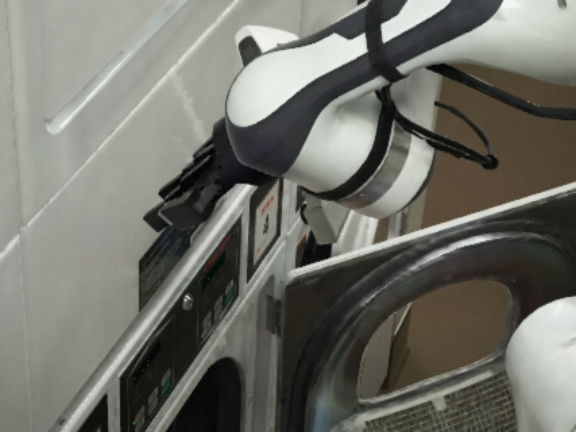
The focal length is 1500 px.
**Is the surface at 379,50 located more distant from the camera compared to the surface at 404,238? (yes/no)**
no

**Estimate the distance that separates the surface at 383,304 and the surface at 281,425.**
0.24 metres

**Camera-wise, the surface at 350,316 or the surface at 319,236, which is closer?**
the surface at 319,236

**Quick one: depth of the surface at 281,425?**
2.23 metres

